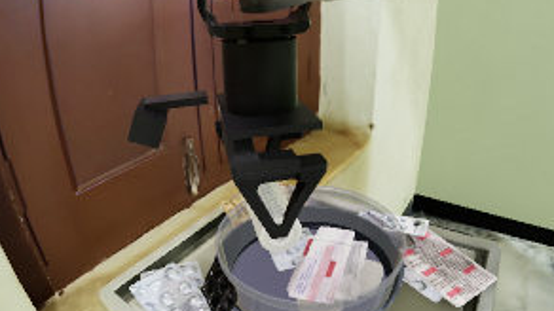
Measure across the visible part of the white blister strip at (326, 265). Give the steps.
True size ≈ 4.1 cm
Edges: (305, 258), (343, 271)
Size in the image = √((343 − 305)² + (271 − 258)²) = 40 px
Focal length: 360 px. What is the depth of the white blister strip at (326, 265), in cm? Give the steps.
Depth = focal length × true size ÷ size in the image = 360 × 4.1 ÷ 40 = 36.9 cm
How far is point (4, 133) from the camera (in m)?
0.334
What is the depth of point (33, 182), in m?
0.384
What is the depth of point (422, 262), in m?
0.378
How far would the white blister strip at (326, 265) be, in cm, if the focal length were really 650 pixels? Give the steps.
Depth = focal length × true size ÷ size in the image = 650 × 4.1 ÷ 40 = 66.6 cm
